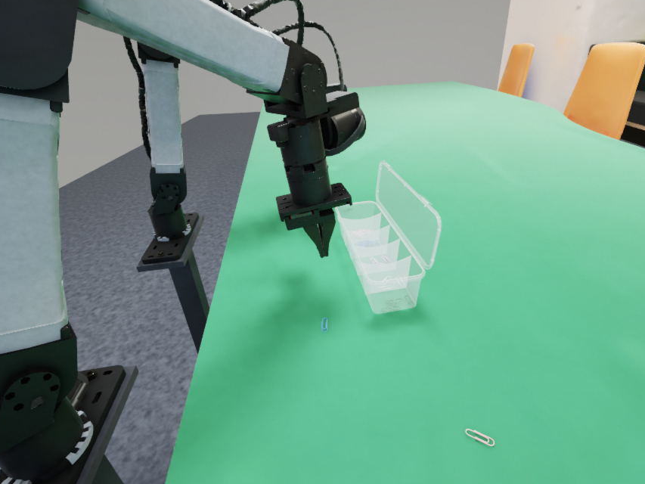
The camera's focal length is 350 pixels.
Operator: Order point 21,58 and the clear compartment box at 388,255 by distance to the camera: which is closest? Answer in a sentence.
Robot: Out of point 21,58 and the clear compartment box at 388,255, closest to the camera is point 21,58.
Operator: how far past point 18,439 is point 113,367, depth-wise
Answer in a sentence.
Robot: Point 113,367 is more remote from the camera than point 18,439 by 147 mm.
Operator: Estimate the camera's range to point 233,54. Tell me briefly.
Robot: The distance between the lens and point 233,54 is 334 mm.
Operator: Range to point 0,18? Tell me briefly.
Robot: Point 0,18 appears at a camera distance of 217 mm.
